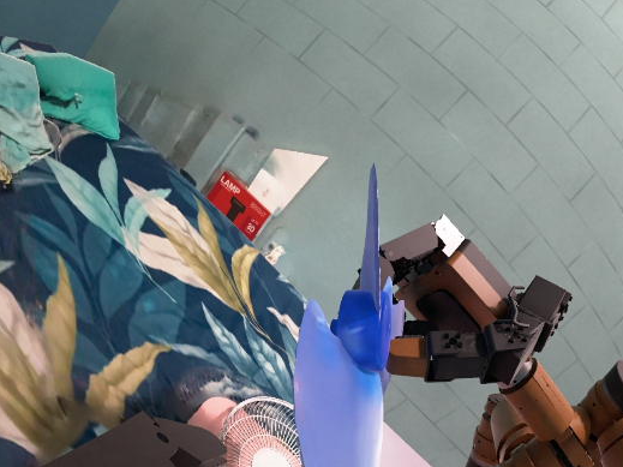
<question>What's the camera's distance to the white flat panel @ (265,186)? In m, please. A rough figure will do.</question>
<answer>1.4 m</answer>
